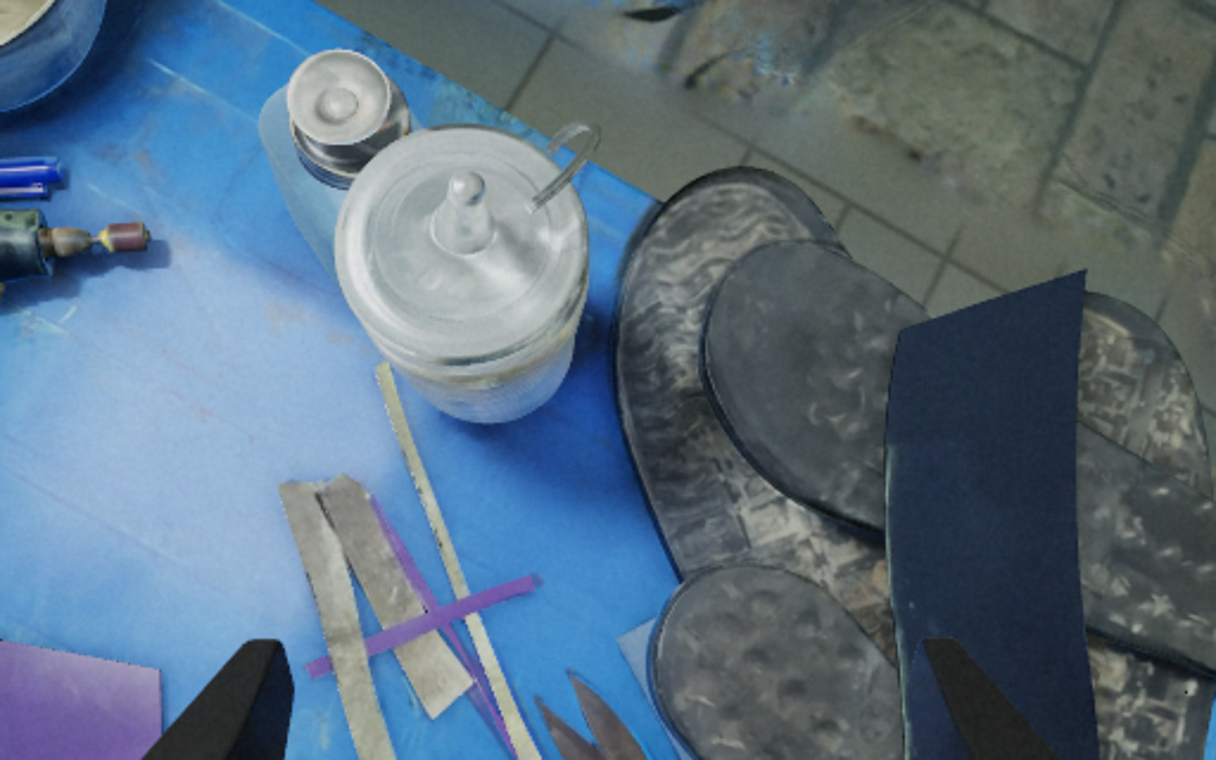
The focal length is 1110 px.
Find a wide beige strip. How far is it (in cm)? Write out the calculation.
Position in the image: (402, 604)
Edges: (335, 475), (400, 624)
Apparent size = sqrt((400 - 335)**2 + (624 - 475)**2) = 163 px
Physical size ~ 5.8 cm
Distance from the camera = focal length * physical size / apparent size = 1110 * 5.8 / 163 = 39.5 cm
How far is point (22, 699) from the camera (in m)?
0.369
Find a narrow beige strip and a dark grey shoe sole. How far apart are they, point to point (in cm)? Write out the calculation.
Narrow beige strip: pixel (388, 395), depth ~ 40.6 cm
Dark grey shoe sole: pixel (796, 402), depth ~ 40.5 cm
Gap in the image plane ~ 14.9 cm
Depth gap = 40.6 - 40.5 = 0.1 cm
Straight-line distance = sqrt(gap in the image plane**2 + depth gap**2) = sqrt(14.9**2 + 0.1**2) = 14.9 cm
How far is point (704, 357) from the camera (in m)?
0.404
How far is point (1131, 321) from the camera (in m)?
0.451
